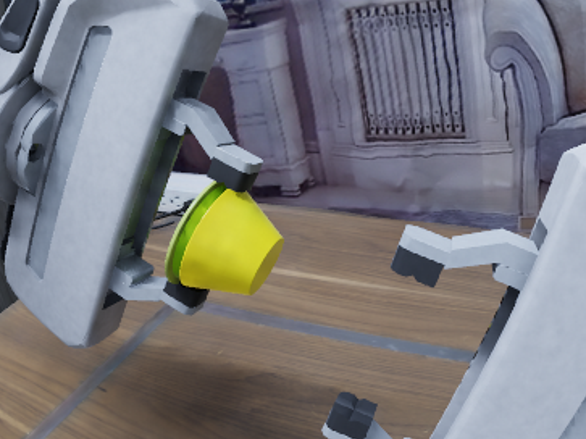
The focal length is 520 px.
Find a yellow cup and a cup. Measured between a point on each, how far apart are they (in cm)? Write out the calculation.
Yellow cup: at (221, 262), depth ≈ 21.9 cm
Cup: at (213, 194), depth ≈ 22.7 cm
Difference in the image plane ≈ 3.0 cm
Depth difference = 22.7 - 21.9 = 0.8 cm
Straight-line distance = sqrt(difference in the image plane^2 + depth difference^2) = sqrt(3.0^2 + 0.8^2) = 3.1 cm
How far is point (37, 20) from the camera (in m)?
0.218
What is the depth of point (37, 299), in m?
0.270
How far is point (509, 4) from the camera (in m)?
0.548
